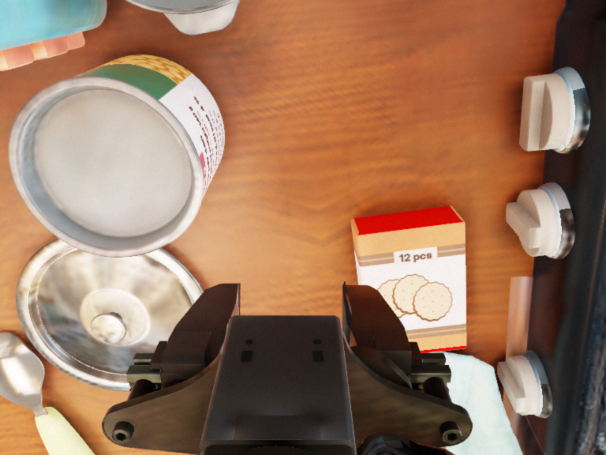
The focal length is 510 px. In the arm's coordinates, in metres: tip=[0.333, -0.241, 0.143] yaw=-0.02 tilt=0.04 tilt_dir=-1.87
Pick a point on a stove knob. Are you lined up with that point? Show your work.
Stove knob: pixel (541, 107)
Where the gripper would land: (294, 245)
Offset right in the picture ≈ 0.097 m
Offset up in the picture ≈ 0.073 m
Picture right, in the arm's axes = (cos(yaw), sin(yaw)) = (cos(-0.02), sin(-0.02)) = (1.000, -0.020)
Picture up, in the arm's axes = (-sin(yaw), cos(yaw)) = (0.020, 1.000)
Move = offset right × picture right + offset up × picture up = 0.097 × (1.000, -0.020) + 0.073 × (0.020, 1.000) = (0.098, 0.071) m
Goal = tip + move = (0.333, -0.241) + (0.098, 0.071) = (0.431, -0.170) m
Distance to move = √(0.098² + 0.071²) = 0.121 m
Lined up (within 0.02 m)? 0.121 ≥ 0.02, so no
